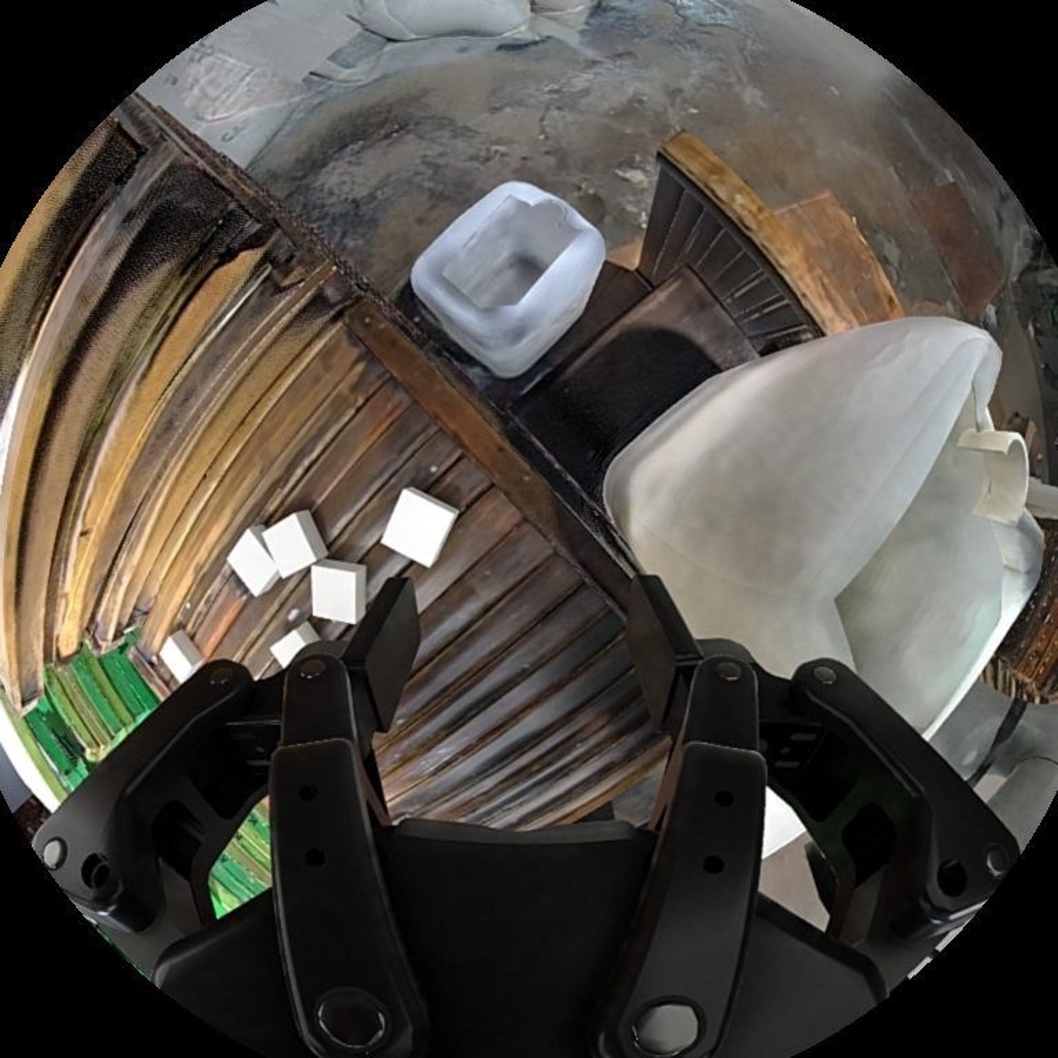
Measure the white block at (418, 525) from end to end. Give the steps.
Physical size: about 5.3 cm
Endpoints: (404, 555), (433, 497)
Apparent size = sqrt((433 - 404)^2 + (555 - 497)^2) = 65 px
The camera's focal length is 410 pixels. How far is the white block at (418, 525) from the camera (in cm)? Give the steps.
Depth = focal length * physical size / apparent size = 410 * 5.3 / 65 = 33.4 cm
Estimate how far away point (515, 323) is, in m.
0.518
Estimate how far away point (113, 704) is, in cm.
60.2
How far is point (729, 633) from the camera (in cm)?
15.7
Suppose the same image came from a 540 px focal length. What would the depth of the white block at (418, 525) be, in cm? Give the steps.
Depth = focal length * physical size / apparent size = 540 * 5.3 / 65 = 44.0 cm
